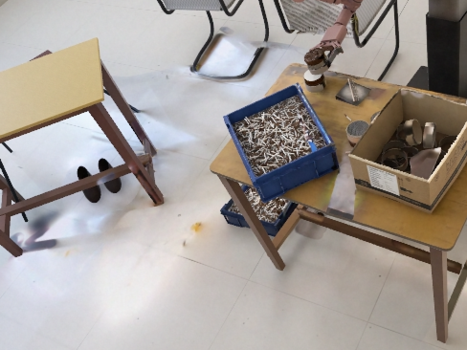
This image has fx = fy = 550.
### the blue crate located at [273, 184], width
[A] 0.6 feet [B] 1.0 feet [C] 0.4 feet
[B]

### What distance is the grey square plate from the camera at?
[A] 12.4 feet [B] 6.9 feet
[B]

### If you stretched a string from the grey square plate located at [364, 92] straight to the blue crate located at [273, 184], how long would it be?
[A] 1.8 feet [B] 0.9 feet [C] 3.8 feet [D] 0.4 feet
[A]

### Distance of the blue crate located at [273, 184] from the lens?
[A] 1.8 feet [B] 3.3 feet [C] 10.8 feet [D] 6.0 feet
[D]

